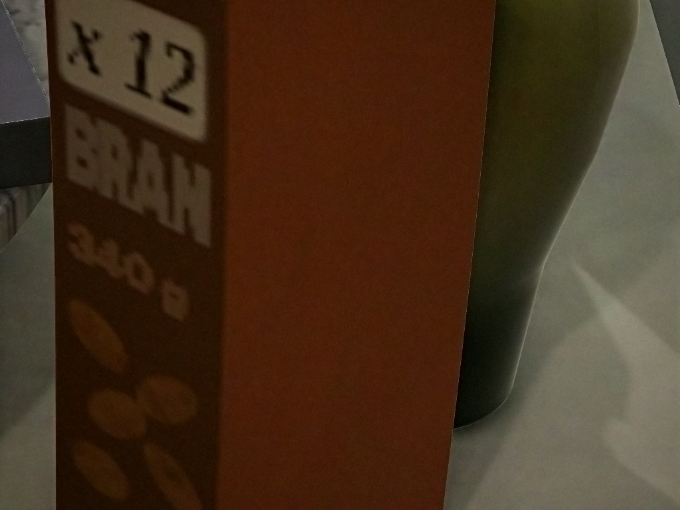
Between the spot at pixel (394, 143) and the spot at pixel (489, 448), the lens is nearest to the spot at pixel (394, 143).
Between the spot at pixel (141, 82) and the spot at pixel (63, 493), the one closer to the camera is the spot at pixel (141, 82).
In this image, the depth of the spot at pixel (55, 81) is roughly 73.8 centimetres.
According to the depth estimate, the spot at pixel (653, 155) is 118.3 centimetres from the camera.
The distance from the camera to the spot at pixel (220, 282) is 72.4 centimetres.
